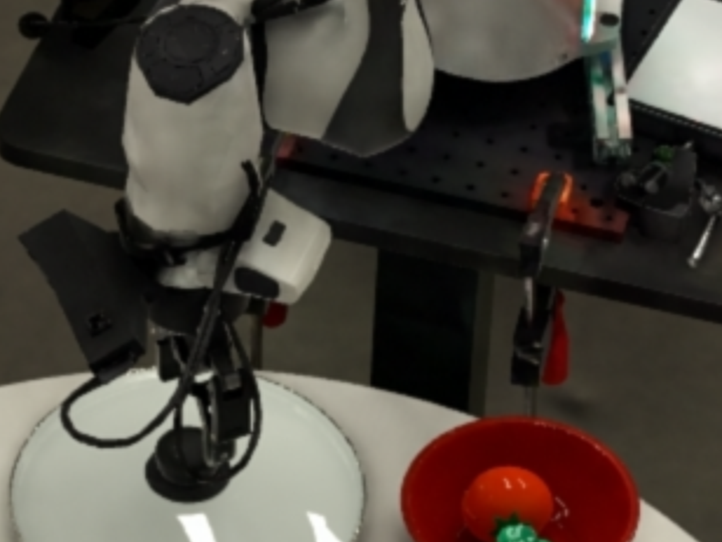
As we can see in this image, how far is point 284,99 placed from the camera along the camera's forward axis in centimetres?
277.8

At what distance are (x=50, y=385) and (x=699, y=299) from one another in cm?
46.3

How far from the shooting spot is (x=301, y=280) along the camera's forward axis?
2788mm

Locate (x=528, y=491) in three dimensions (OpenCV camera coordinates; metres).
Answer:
(0.114, 0.149, 2.954)

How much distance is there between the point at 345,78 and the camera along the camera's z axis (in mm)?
2760

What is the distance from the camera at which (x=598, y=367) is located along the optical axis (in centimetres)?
417.3

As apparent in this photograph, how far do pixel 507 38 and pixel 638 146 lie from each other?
125 millimetres

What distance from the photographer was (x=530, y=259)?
9.884ft

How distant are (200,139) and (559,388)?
1476 mm

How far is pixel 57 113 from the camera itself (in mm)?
3149

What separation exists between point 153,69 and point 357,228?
1.324 ft

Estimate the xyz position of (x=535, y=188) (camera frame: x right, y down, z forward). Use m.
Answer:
(0.123, -0.058, 3.075)

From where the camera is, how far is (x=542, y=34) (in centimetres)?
310.6

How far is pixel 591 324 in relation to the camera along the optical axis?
4.214m
